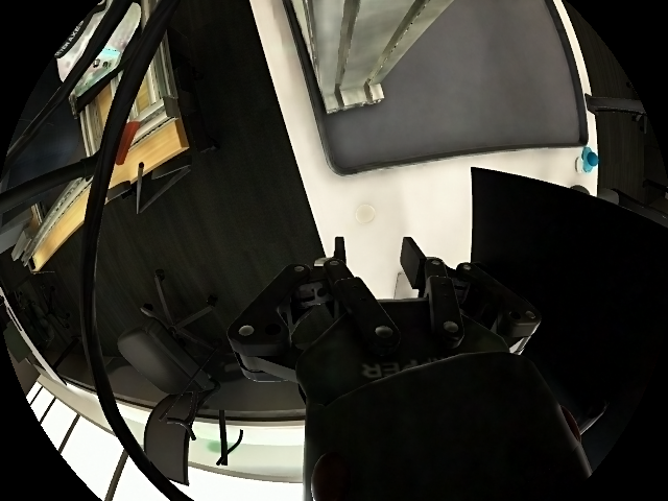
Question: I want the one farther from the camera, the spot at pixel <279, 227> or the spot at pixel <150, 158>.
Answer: The spot at pixel <279, 227>

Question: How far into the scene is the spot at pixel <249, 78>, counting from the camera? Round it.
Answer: 80 centimeters

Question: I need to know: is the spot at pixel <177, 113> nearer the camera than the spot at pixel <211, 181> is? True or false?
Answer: True

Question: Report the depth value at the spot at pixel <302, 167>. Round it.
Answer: 34 centimeters

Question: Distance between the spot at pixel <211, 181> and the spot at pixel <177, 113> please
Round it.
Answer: 78 centimeters

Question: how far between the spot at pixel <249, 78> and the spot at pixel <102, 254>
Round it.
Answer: 156 centimeters

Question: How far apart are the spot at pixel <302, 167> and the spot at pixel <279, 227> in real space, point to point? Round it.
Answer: 79 centimeters

